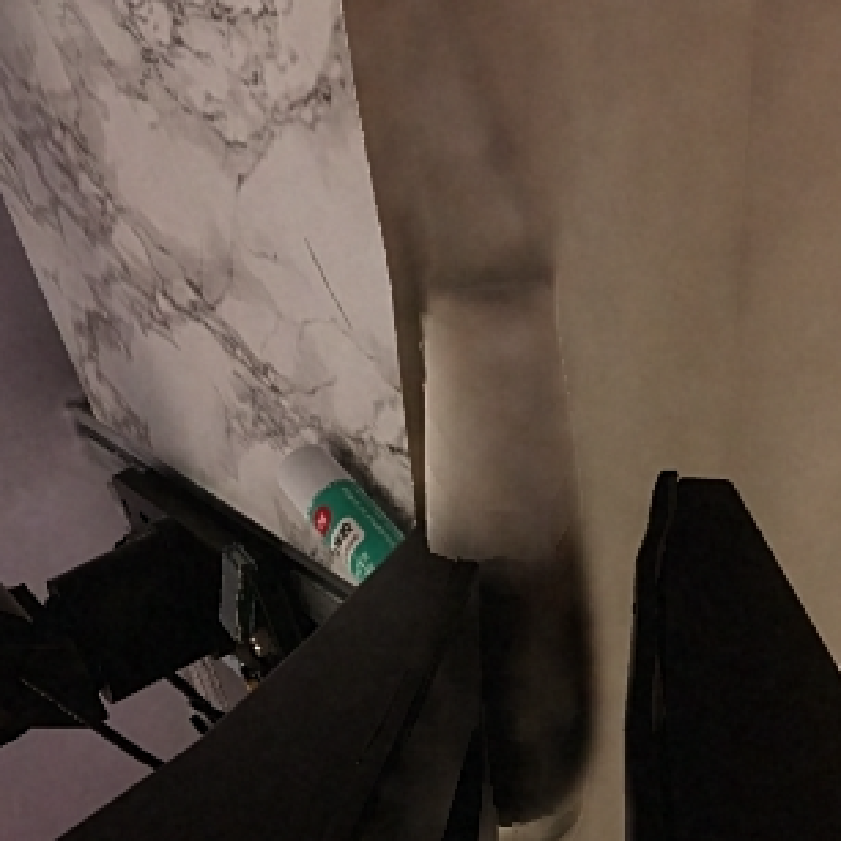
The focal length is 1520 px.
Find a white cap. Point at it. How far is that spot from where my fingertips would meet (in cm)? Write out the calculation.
Where the fingertips would meet: pixel (532, 597), depth ≈ 9.9 cm
White cap: pixel (302, 480), depth ≈ 47.6 cm
Forward = object depth − fingertip depth = 47.6 − 9.9 = 37.7 cm
Right of the fingertips ≈ -9.0 cm
Down from the fingertips ≈ -1.9 cm
Straight-line distance = √(forward² + right² + down²) = √(37.7² + (-9.0)² + (-1.9)²) = 38.8 cm
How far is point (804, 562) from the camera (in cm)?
17.4
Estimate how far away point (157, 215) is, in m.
0.543
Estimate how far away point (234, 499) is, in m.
0.632
